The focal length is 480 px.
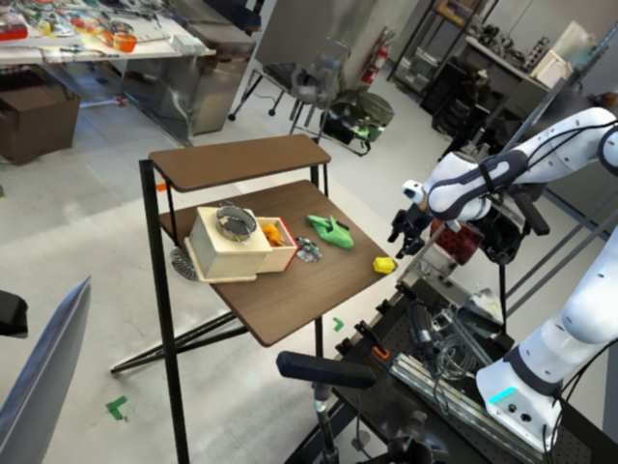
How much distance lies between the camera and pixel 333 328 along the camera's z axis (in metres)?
2.26

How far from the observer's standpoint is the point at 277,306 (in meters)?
1.19

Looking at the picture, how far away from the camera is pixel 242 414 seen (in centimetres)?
173.3

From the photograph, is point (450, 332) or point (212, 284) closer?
point (212, 284)

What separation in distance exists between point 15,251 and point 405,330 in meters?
1.46

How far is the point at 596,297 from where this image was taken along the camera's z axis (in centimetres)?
92.3

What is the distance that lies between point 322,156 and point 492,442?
961 mm

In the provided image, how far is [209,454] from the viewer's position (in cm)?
157.5

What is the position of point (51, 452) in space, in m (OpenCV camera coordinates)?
(-0.737, 0.632, 1.380)

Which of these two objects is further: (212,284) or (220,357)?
(220,357)

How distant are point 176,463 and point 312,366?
1.00 metres

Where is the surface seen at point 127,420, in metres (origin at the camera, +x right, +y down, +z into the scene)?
(-0.578, 0.602, 1.538)

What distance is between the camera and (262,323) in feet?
3.69

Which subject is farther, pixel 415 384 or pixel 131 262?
pixel 131 262

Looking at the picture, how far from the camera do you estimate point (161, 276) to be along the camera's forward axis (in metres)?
1.25

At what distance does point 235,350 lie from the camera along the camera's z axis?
6.298 feet

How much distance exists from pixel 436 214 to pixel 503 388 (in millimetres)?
430
